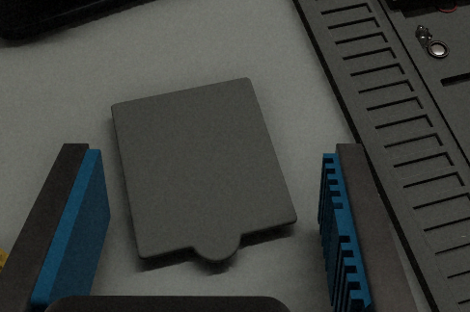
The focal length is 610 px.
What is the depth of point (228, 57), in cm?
18.9
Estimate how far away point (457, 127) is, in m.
0.17
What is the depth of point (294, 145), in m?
0.17
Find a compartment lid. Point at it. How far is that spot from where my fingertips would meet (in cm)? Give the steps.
Where the fingertips would meet: at (213, 183), depth ≈ 14.9 cm
Compartment lid: at (203, 134), depth ≈ 16.7 cm
Forward = object depth − fingertip depth = 16.7 − 14.9 = 1.8 cm
Right of the fingertips ≈ -0.4 cm
Down from the fingertips ≈ -1.2 cm
Total distance = √(forward² + right² + down²) = √(1.8² + (-0.4)² + (-1.2)²) = 2.2 cm
